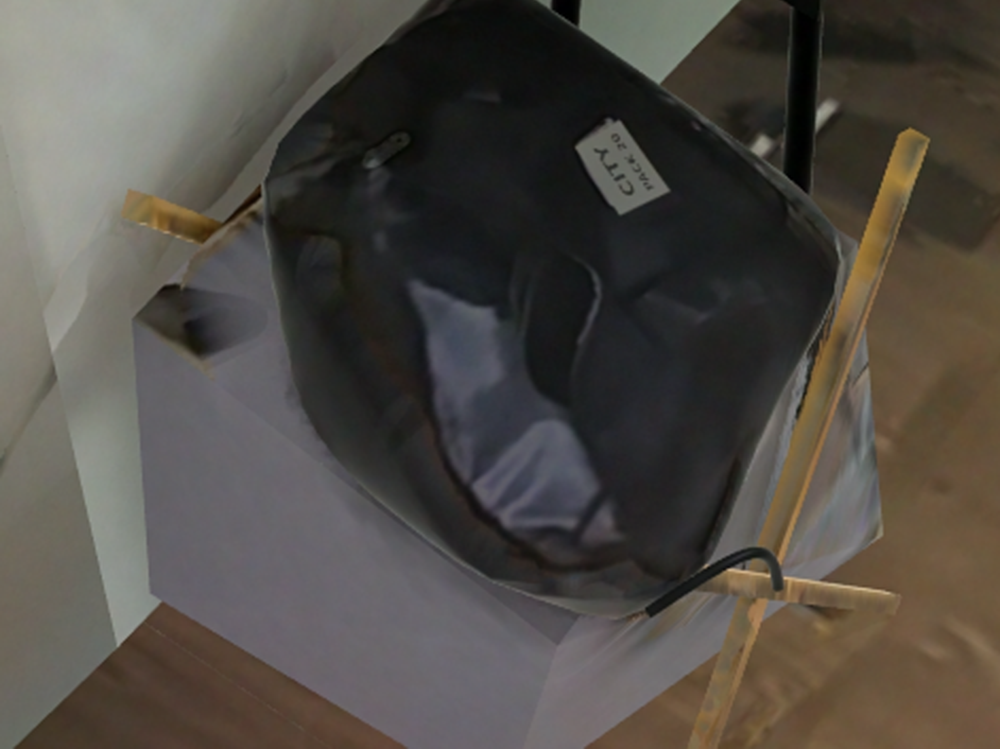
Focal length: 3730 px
Input: width check, the black bag vs 2 feet: is it wider
Return a boolean.
Output: false
